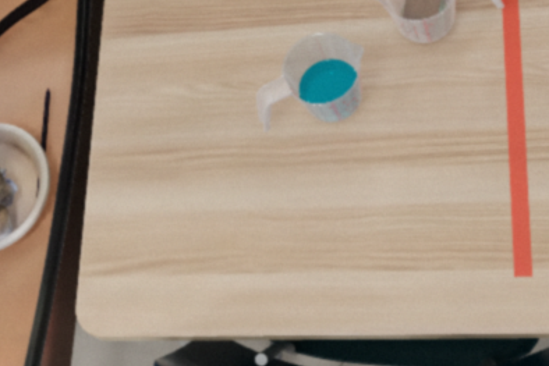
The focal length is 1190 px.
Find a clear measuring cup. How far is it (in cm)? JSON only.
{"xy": [315, 61], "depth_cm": 147.1}
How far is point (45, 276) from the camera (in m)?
1.481
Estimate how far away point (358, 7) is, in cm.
152.1
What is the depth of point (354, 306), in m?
1.370
